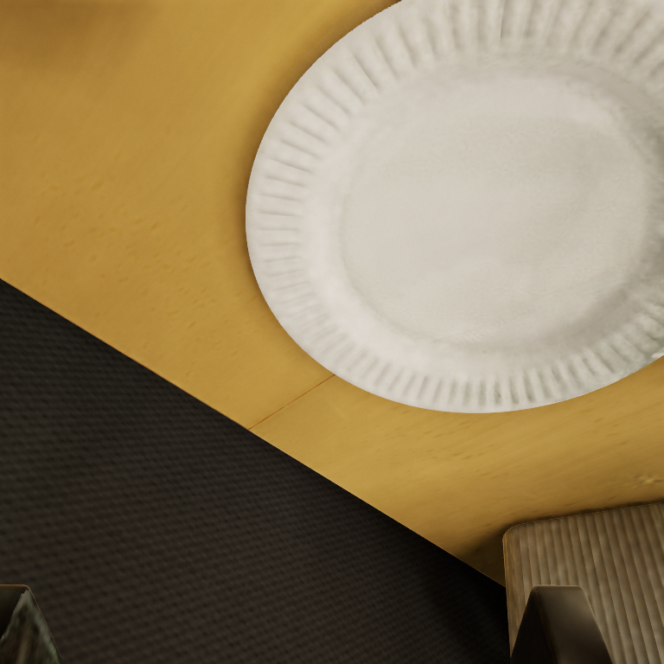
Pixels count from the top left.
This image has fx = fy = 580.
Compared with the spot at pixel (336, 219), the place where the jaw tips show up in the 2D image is lower.
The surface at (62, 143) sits 239 mm from the gripper's fingertips.
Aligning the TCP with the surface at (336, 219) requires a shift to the right.
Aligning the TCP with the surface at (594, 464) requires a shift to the right.
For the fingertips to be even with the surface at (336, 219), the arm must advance 202 mm.
